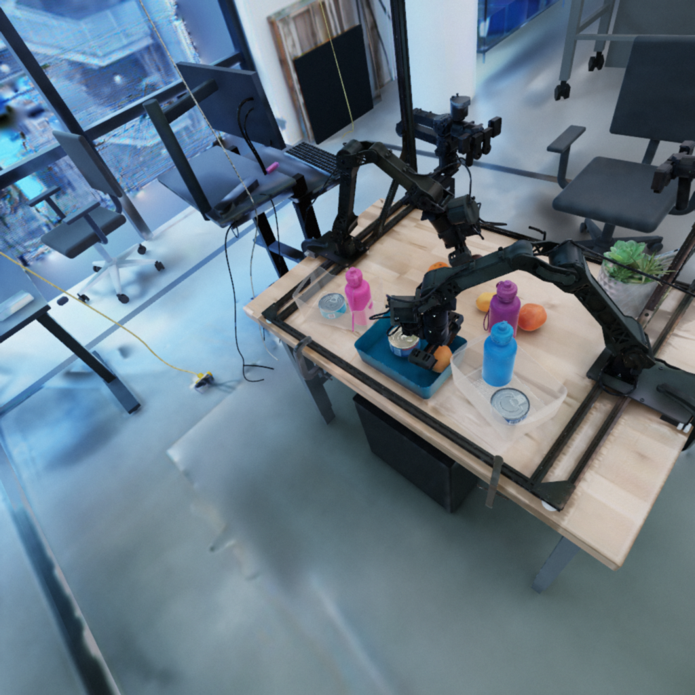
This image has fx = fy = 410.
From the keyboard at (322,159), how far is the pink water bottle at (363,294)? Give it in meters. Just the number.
0.99
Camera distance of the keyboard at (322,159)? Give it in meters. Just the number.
1.84
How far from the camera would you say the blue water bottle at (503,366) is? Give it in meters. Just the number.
0.95
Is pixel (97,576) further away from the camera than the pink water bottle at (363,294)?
Yep.
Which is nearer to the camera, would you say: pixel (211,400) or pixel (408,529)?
pixel (408,529)
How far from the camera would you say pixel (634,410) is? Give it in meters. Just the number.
0.92
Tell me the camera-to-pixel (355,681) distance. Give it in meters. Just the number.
1.38
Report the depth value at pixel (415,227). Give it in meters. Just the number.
1.52
